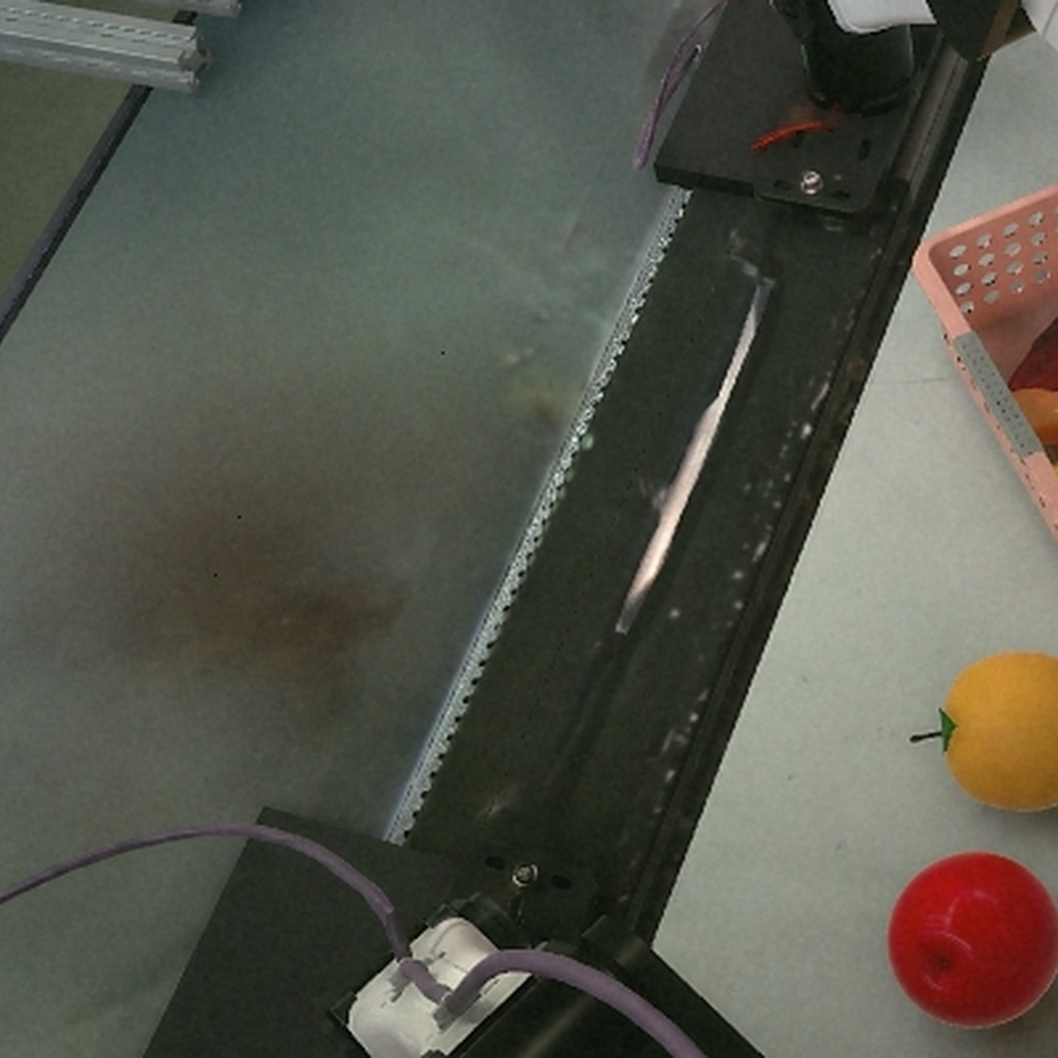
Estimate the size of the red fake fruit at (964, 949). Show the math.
True span ≈ 7.8 cm
Opposite edges: (912, 1002), (1036, 878)
Apparent span = √((1036 − 912)² + (1002 − 878)²) = 175 px
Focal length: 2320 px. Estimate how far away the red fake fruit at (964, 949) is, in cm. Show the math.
Distance from the camera = focal length × true span / apparent span = 2320 × 7.8 / 175 = 103.4 cm
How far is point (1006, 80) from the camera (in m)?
1.360
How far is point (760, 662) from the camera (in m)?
1.182
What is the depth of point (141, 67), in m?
1.448
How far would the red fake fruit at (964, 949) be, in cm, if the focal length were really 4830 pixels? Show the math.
Distance from the camera = focal length × true span / apparent span = 4830 × 7.8 / 175 = 215.3 cm
